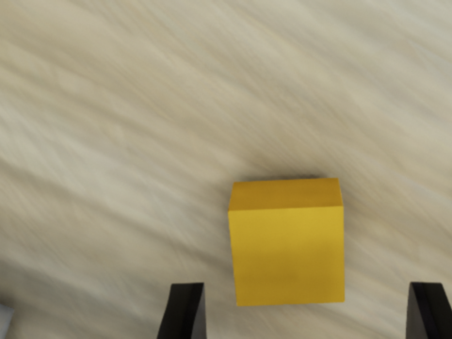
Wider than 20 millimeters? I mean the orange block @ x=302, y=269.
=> Yep.
